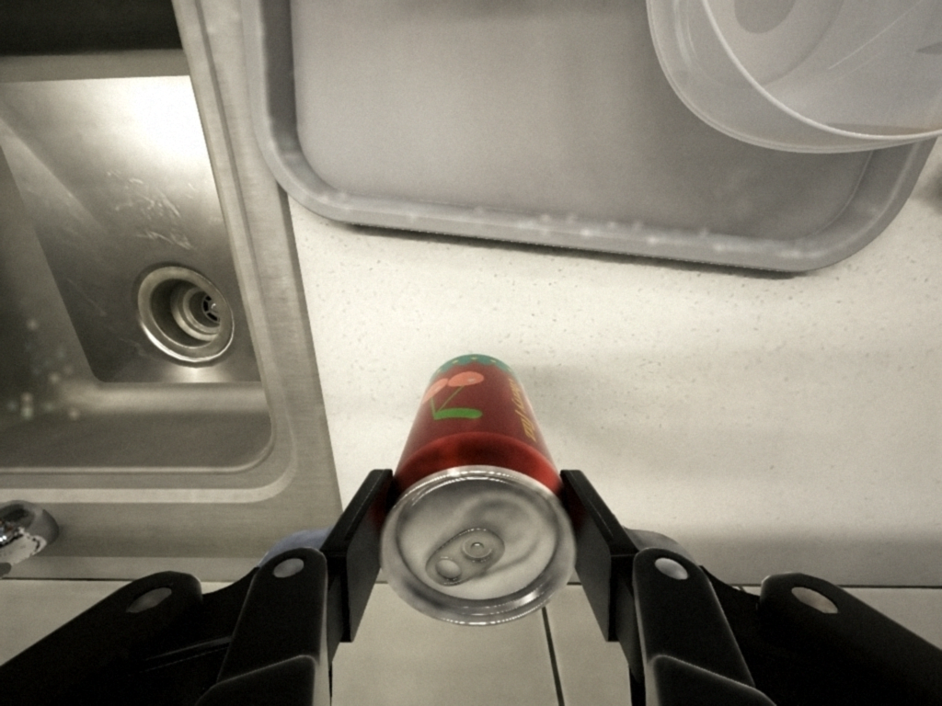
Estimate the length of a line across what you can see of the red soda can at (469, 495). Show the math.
Actual size: about 5.1 cm
Endpoints: (379, 532), (553, 461)
Size in the image = sqrt((553 - 379)^2 + (532 - 461)^2) = 188 px
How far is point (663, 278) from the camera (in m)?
0.23
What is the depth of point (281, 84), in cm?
19.1
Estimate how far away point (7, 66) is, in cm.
30.0
